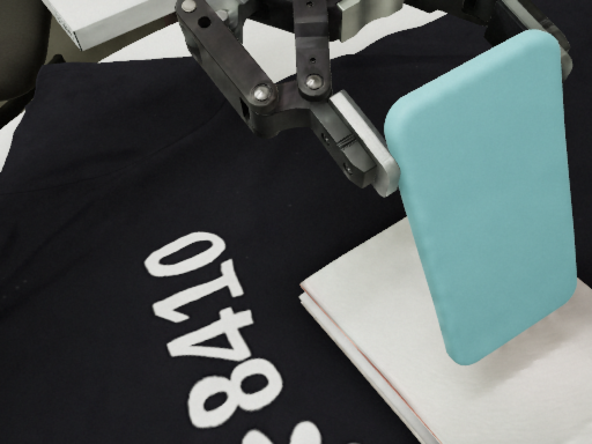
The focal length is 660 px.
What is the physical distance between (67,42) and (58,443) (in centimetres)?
184.4

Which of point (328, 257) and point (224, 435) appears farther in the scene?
point (328, 257)

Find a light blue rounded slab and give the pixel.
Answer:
[458,125]

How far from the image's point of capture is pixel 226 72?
0.778 feet

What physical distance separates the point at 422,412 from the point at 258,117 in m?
0.180

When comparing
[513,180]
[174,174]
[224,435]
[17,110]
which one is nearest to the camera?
[513,180]

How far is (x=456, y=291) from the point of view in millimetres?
267

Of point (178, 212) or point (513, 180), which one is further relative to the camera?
point (178, 212)

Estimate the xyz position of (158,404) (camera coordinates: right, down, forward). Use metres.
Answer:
(-0.080, 0.106, 0.383)

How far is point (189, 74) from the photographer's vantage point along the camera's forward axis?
1.904ft

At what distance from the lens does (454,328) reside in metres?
0.279

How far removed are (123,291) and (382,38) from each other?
313mm

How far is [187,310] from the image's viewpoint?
1.395 feet

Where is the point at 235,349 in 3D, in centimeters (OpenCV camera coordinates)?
(-3.7, 7.8, 40.2)

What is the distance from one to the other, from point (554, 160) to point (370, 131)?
0.079 metres

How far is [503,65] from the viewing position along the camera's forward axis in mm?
220

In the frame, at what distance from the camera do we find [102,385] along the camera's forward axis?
15.57 inches

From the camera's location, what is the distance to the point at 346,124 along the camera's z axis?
233 millimetres
